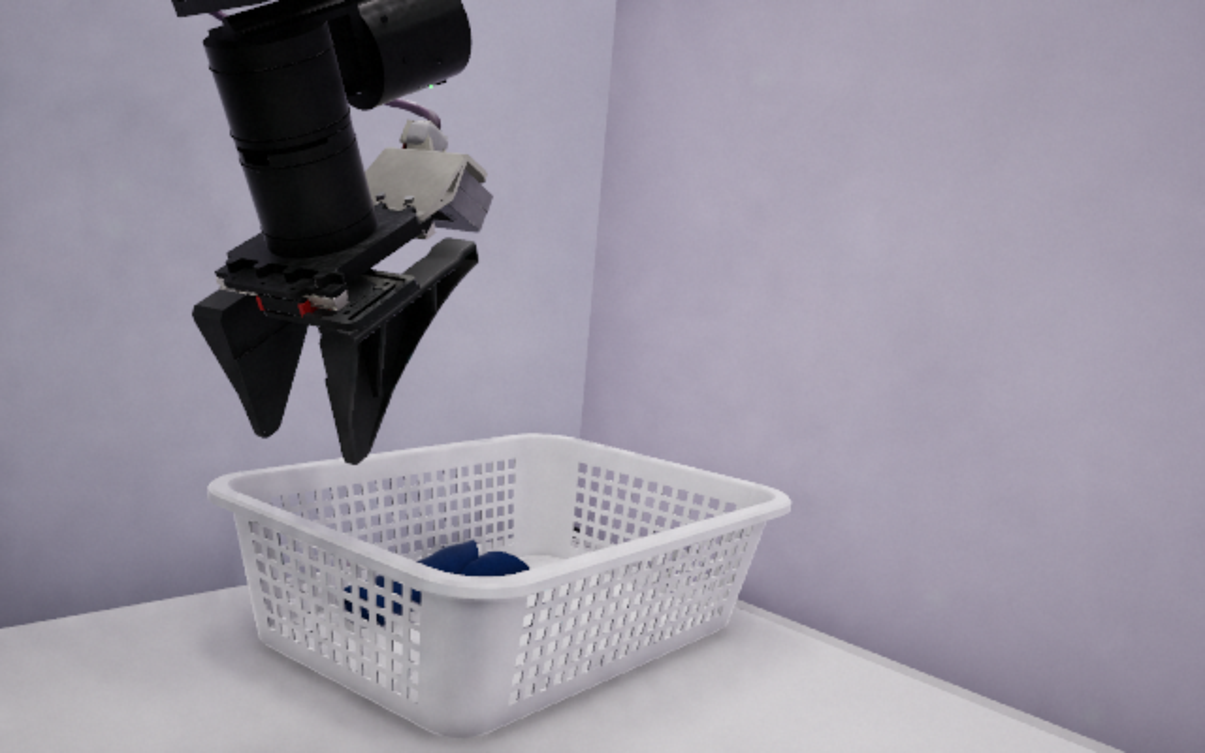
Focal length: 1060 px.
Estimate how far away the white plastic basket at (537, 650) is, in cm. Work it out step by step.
Actual size ≈ 36.8 cm
Edge pixels: (254, 618), (754, 550)
Size in pixels = √((754 − 254)² + (618 − 550)²) = 505 px
Distance from the camera = focal length × actual size / size in pixels = 1060 × 36.8 / 505 = 77.2 cm
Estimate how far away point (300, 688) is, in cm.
63.5
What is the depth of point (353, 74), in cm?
52.1
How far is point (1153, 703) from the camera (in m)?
0.672
